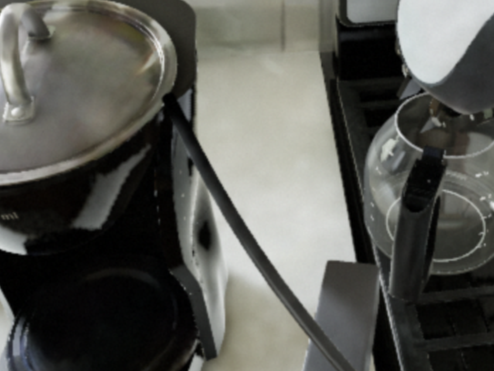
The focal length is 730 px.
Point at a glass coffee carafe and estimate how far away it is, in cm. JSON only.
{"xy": [476, 183], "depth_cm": 64.8}
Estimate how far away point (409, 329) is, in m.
0.669
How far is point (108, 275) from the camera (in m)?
0.694
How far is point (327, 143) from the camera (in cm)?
92.0
